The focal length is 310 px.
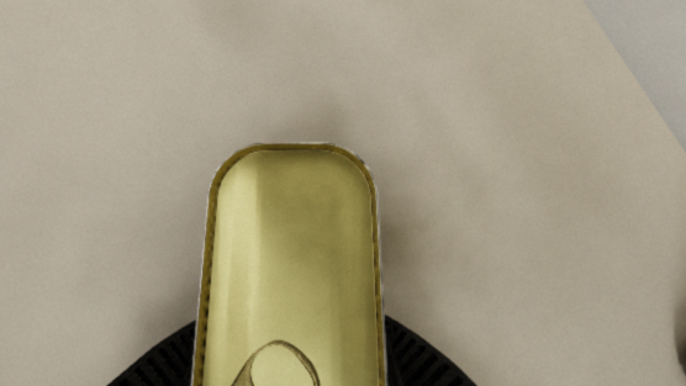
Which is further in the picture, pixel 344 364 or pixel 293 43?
pixel 293 43

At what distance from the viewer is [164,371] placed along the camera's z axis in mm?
101

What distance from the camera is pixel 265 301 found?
0.316 feet

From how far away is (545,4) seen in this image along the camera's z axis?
26.5 cm

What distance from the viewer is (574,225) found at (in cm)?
23.9

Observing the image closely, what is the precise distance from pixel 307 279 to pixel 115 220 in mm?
104

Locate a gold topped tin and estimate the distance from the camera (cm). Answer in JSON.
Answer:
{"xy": [289, 234], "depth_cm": 10.1}

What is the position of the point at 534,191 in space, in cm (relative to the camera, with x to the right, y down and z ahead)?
(12.7, -0.2, 23.1)

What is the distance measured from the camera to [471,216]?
21.0 centimetres

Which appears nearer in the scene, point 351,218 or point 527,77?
point 351,218

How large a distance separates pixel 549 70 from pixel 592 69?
0.046 meters

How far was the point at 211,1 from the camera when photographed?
6.52 inches

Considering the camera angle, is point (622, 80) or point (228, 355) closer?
point (228, 355)

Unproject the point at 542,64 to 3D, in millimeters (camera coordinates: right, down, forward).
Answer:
(148, -99, 253)

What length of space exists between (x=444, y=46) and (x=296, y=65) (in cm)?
10.9

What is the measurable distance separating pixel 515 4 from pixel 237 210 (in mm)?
273

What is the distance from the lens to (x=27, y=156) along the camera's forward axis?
0.126m

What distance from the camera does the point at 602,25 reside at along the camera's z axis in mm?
283
